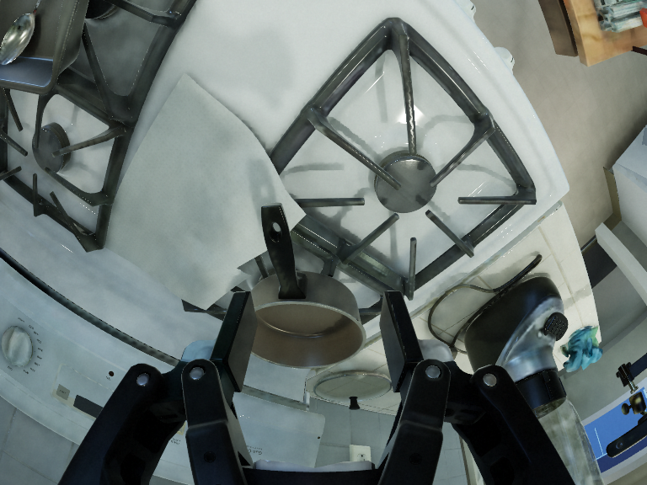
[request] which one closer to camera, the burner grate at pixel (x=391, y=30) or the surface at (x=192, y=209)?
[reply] the burner grate at pixel (x=391, y=30)
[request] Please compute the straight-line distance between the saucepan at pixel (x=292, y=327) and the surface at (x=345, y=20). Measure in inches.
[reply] approximately 15.0 inches
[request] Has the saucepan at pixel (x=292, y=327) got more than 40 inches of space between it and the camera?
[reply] no
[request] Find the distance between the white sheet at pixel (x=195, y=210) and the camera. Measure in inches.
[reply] approximately 11.7 inches
